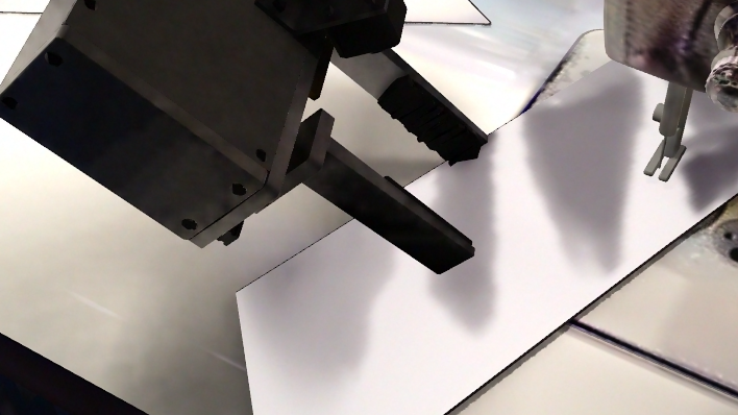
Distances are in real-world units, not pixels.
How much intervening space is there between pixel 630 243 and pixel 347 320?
120 millimetres

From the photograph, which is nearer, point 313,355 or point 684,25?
point 684,25

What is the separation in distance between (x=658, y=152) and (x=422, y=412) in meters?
0.164

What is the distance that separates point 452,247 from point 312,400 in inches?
3.15

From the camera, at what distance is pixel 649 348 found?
410 millimetres

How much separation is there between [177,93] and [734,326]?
229 millimetres

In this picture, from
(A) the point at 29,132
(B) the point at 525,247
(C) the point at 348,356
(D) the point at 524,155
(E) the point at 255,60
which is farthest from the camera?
(D) the point at 524,155

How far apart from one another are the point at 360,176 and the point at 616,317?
115 mm

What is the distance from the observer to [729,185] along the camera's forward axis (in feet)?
1.522

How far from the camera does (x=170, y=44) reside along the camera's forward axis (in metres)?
0.340

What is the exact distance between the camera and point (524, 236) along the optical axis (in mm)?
448

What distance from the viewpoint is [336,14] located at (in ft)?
1.247

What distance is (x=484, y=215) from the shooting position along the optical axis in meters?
0.457

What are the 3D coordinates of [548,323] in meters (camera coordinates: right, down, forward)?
(0.069, 0.045, 0.417)

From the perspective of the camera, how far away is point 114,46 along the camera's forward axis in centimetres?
32.3

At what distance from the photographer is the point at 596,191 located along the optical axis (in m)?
0.464

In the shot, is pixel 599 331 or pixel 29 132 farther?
pixel 599 331

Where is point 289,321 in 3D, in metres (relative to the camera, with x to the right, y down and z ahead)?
(-0.031, 0.044, 0.422)

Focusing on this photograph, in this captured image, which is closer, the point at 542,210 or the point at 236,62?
the point at 236,62

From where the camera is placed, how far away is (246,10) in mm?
373

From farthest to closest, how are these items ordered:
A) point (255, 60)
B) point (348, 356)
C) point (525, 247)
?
point (525, 247) > point (348, 356) > point (255, 60)

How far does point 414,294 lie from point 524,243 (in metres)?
0.052

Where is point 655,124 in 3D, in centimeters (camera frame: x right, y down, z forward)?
(12.9, -3.7, 49.1)
